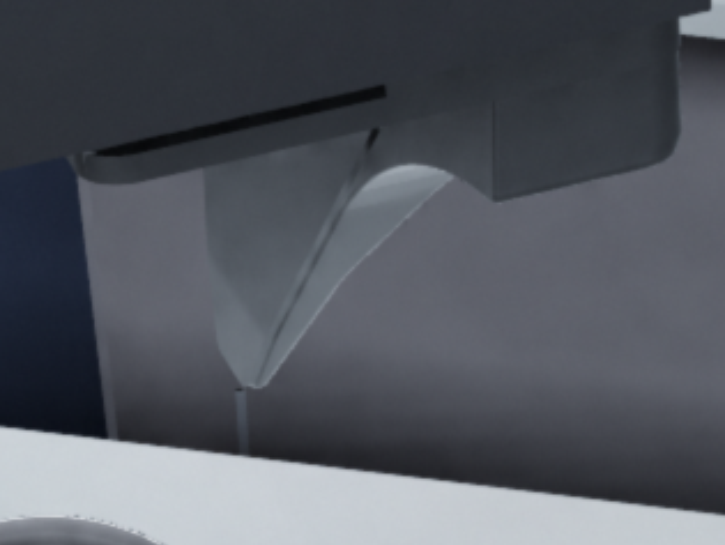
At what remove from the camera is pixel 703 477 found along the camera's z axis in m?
1.167

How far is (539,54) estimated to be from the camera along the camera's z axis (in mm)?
366

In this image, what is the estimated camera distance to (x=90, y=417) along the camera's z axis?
1.372 m

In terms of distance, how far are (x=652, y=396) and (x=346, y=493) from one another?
1.546ft

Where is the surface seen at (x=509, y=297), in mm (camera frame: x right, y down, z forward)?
(42, 7, 1090)

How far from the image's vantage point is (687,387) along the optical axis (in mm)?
1124

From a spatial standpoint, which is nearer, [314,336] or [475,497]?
[475,497]

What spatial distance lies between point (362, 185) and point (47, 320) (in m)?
0.983

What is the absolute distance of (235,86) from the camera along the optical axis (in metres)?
0.303

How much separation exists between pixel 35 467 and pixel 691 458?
1.701ft

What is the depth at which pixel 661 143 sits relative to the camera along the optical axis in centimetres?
37.7

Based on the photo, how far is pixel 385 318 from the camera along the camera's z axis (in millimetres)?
1104

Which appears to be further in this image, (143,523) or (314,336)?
(314,336)

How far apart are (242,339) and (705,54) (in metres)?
0.528

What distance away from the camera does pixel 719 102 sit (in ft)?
3.296

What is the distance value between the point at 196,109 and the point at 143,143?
0.183 ft

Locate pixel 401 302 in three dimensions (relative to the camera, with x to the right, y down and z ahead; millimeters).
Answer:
(11, 8, 1096)

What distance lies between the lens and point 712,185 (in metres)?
1.037

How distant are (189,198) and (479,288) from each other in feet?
0.288

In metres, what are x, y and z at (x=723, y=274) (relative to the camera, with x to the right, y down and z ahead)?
(0.100, 0.001, 1.073)
